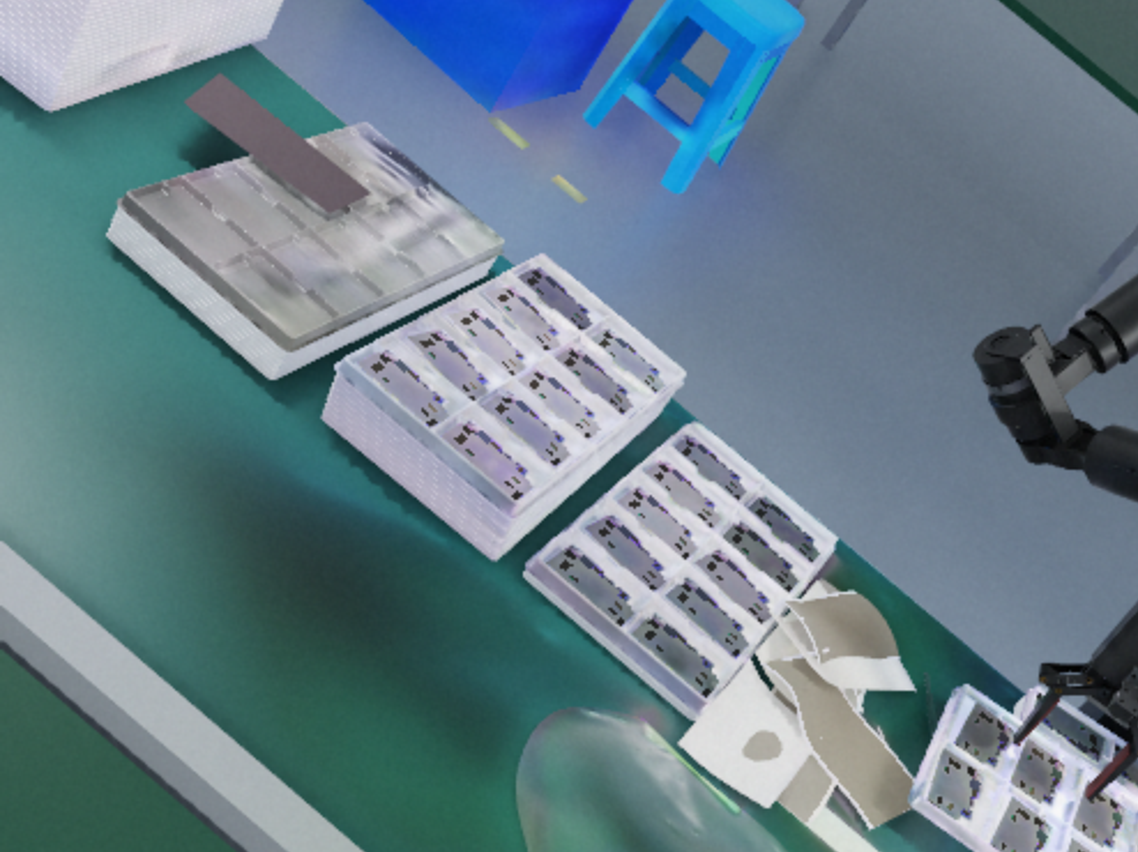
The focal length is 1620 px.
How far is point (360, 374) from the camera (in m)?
1.533
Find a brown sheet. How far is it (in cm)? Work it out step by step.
Pixel: (823, 708)
Opposite edges: (781, 658), (900, 814)
Span in pixels = sqrt((900 - 781)^2 + (814 - 658)^2) = 196 px
Physical span ≈ 19.7 cm
Depth = focal length * physical span / span in pixels = 1620 * 19.7 / 196 = 162.8 cm
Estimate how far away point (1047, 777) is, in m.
1.738
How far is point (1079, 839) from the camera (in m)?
1.689
